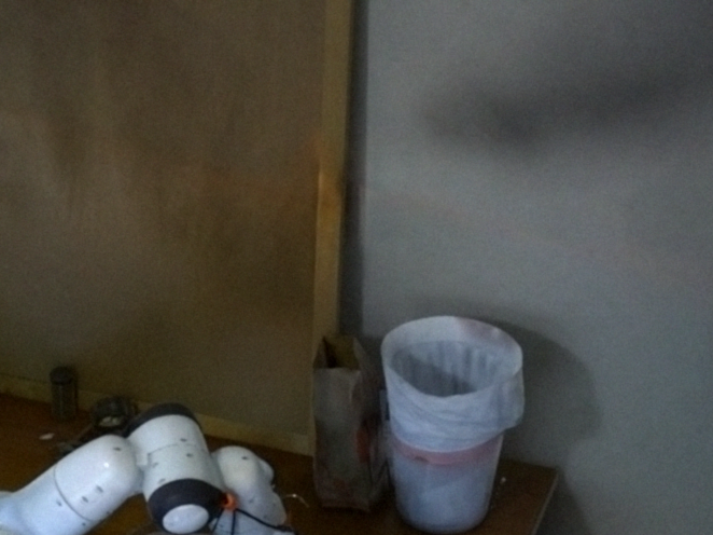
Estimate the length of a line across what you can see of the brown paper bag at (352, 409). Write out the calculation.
Actual span ≈ 30.4 cm
Edges: (351, 336), (354, 509)
Span in pixels = √((354 - 351)² + (509 - 336)²) = 173 px
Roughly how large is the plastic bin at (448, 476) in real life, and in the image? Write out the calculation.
Actual span ≈ 37.2 cm
Edges: (448, 316), (469, 529)
Span in pixels = √((469 - 448)² + (529 - 316)²) = 214 px
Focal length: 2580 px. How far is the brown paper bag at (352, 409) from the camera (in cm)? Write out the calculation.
Depth = focal length · actual span / span in pixels = 2580 · 30.4 / 173 = 453.4 cm
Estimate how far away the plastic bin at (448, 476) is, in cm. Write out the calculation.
Depth = focal length · actual span / span in pixels = 2580 · 37.2 / 214 = 448.5 cm
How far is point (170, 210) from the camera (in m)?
4.509
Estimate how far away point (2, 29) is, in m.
4.432
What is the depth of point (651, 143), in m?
4.211
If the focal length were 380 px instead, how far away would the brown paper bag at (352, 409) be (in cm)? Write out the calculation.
Depth = focal length · actual span / span in pixels = 380 · 30.4 / 173 = 66.8 cm
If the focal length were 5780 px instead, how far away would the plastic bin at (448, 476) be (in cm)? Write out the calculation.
Depth = focal length · actual span / span in pixels = 5780 · 37.2 / 214 = 1004.7 cm
